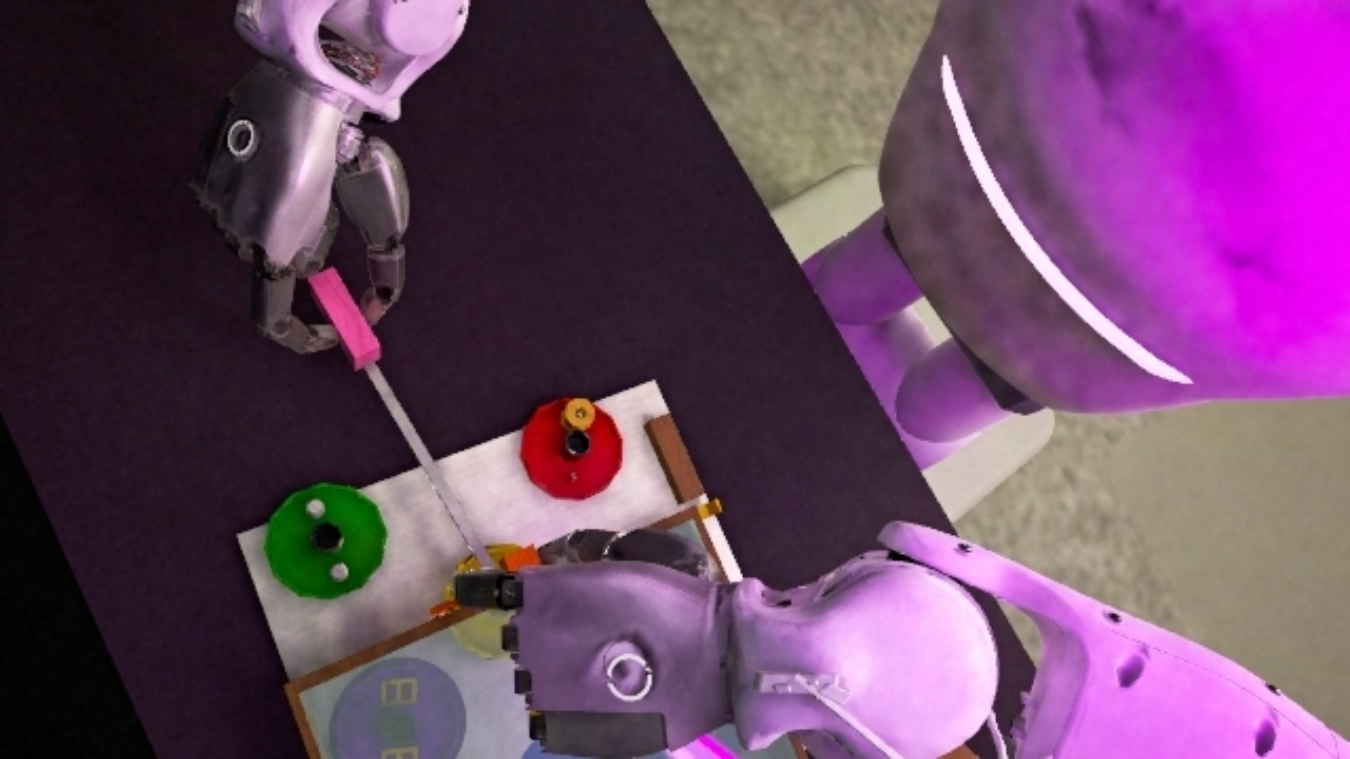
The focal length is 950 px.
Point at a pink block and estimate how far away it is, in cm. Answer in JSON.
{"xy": [342, 308], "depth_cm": 61.6}
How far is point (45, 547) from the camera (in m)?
1.210
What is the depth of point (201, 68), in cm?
70.3
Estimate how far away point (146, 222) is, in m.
0.660
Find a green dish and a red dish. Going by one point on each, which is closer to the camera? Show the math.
Green dish: at (317, 532), depth ≈ 61.5 cm
Red dish: at (557, 450), depth ≈ 69.0 cm
Depths: 61.5 < 69.0
Closer: green dish
